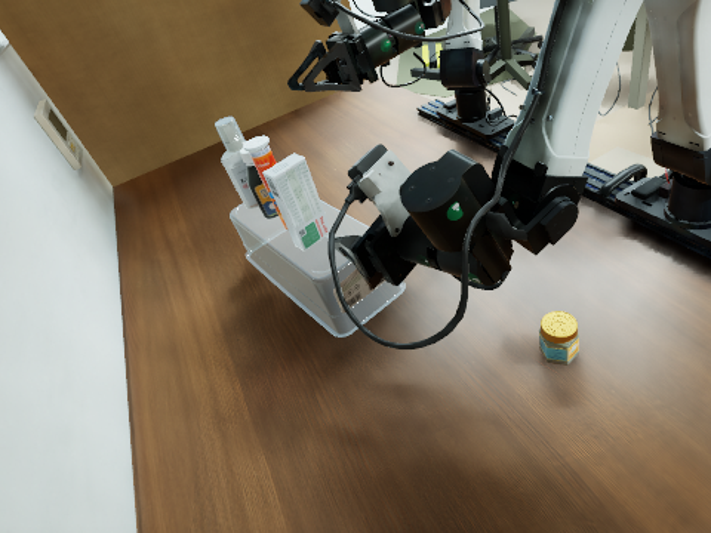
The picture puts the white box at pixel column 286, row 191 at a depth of 59.7 centimeters.
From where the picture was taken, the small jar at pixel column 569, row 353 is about 50.3 centimeters away.
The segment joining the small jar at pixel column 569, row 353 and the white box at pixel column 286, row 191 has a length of 38.8 centimeters.
